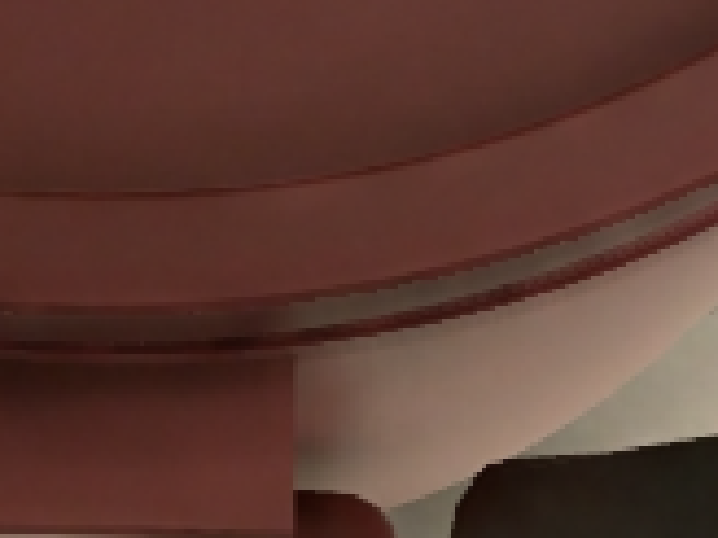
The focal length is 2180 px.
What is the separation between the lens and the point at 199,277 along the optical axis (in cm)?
10.9

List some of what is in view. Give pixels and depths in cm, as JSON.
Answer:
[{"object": "pinkish red lunch box container", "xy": [133, 492], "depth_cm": 11.5}]

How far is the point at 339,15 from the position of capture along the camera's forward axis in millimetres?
128

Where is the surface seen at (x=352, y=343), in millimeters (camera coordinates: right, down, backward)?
(0, 4, -117)

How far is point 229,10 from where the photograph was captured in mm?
127

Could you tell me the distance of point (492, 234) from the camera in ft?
0.37

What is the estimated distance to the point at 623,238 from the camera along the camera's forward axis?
117mm

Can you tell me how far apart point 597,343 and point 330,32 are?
0.093 feet

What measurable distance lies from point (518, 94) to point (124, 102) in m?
0.02

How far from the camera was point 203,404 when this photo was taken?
116 millimetres

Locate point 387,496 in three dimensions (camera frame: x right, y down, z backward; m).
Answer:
(0.002, 0.018, -0.173)

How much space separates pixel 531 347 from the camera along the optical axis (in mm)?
132

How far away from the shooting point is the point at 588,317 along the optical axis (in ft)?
0.43
